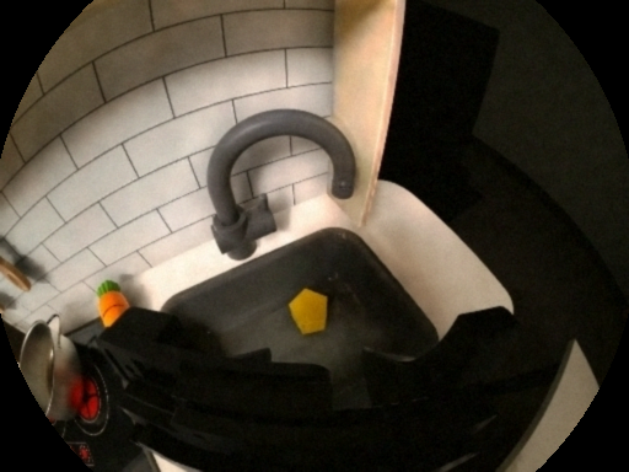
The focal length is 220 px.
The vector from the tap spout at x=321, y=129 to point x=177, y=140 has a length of 11.7 centimeters.
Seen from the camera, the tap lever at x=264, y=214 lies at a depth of 21.3 centimeters.
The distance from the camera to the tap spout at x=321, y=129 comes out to 14.2 centimeters.
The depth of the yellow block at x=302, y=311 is 21.1 centimeters.
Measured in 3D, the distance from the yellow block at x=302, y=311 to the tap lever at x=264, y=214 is 10.2 centimeters.
